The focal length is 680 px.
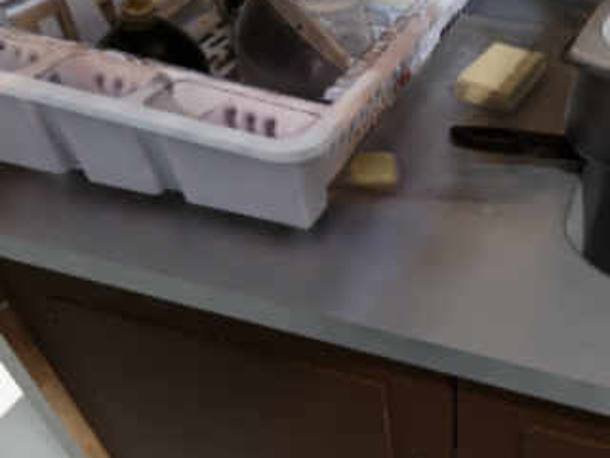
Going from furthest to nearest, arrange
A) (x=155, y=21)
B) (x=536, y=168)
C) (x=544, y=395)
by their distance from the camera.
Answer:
(x=155, y=21) > (x=536, y=168) > (x=544, y=395)

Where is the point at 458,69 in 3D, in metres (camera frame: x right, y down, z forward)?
(0.172, -0.177, 0.750)

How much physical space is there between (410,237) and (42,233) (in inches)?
11.79

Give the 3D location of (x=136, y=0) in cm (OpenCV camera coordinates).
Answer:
(-14.2, -20.2, 67.2)

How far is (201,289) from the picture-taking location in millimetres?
547

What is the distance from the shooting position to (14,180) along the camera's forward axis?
68.5 cm

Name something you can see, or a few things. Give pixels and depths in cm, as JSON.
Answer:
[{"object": "white dish rack", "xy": [96, 98], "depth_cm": 53.5}]

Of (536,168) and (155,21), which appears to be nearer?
(536,168)

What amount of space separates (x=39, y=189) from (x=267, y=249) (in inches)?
9.01

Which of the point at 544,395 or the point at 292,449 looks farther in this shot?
the point at 292,449

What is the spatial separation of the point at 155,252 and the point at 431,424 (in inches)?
10.37

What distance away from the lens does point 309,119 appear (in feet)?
1.713

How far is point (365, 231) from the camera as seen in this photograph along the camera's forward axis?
56.2 cm

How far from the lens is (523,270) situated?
50.1 cm

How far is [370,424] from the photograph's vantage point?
0.596m

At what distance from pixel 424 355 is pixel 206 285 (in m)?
0.174

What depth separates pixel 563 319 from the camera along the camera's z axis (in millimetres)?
458

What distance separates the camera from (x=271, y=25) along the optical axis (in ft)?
1.957
